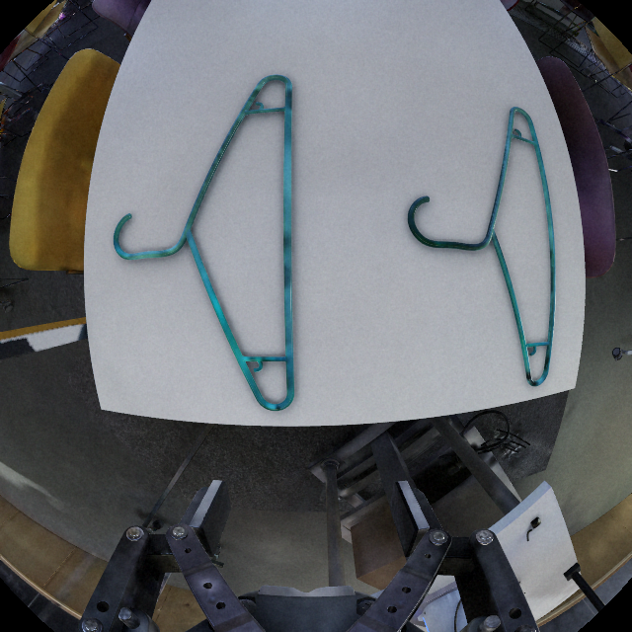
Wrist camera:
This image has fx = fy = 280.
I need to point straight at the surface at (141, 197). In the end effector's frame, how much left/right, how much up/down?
8.5 inches to the left and 8.8 inches up

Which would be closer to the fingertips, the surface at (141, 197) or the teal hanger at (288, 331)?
The teal hanger at (288, 331)

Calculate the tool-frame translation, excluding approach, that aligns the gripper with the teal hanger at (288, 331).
1.0 inches to the left and 2.3 inches up

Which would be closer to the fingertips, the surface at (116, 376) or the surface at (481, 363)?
The surface at (481, 363)

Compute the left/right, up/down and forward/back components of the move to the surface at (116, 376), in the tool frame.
10.6 inches to the left, 0.4 inches down and 6.9 inches forward

